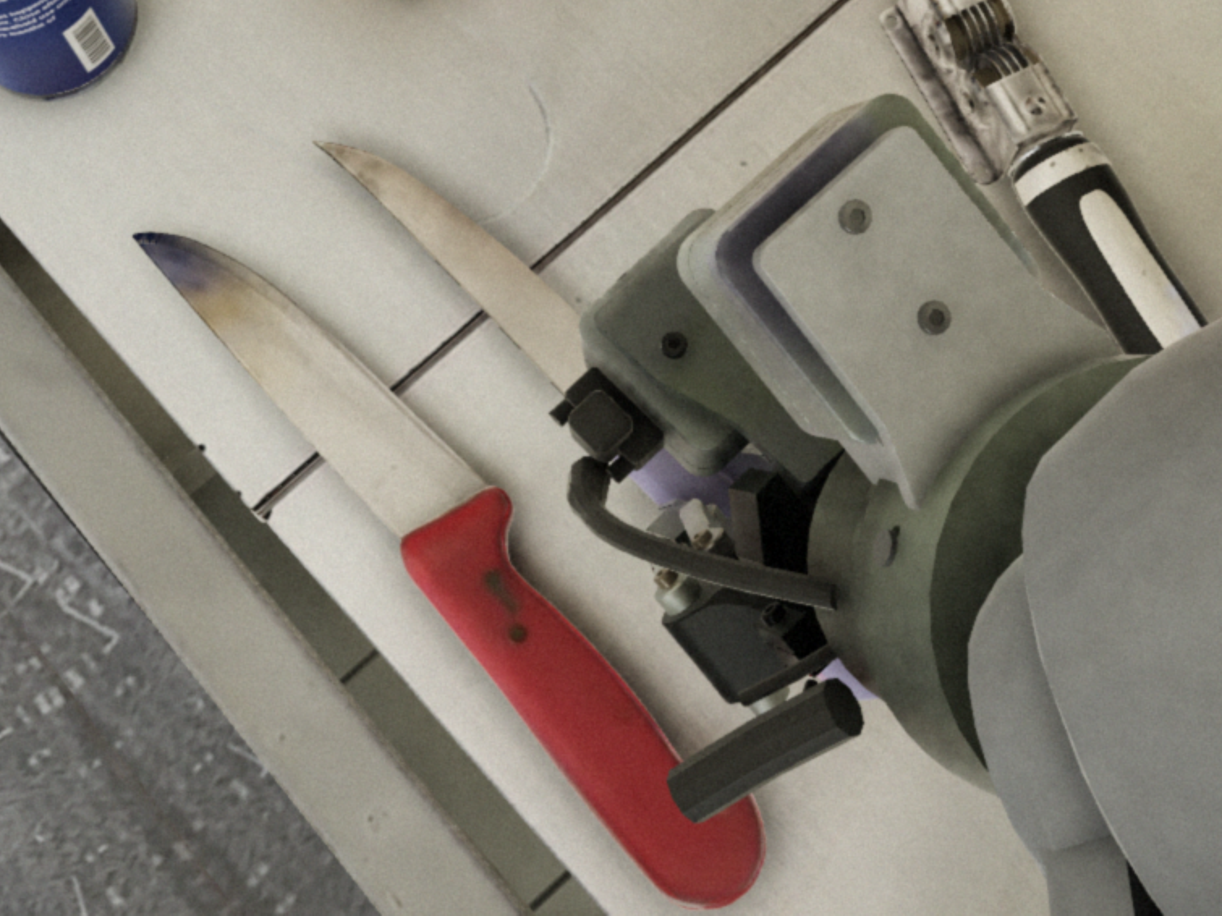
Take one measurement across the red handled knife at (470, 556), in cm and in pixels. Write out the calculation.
Physical size ≈ 24.4 cm
Endpoints: (225, 254), (744, 893)
Size in the image = √((744 - 225)² + (893 - 254)²) = 823 px
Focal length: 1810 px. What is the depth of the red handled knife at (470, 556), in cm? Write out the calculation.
Distance = focal length × physical size / size in the image = 1810 × 24.4 / 823 = 53.7 cm
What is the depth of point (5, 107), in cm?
59.9
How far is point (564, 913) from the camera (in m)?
1.224
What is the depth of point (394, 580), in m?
0.538
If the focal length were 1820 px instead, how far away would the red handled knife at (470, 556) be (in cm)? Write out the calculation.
Distance = focal length × physical size / size in the image = 1820 × 24.4 / 823 = 54.0 cm
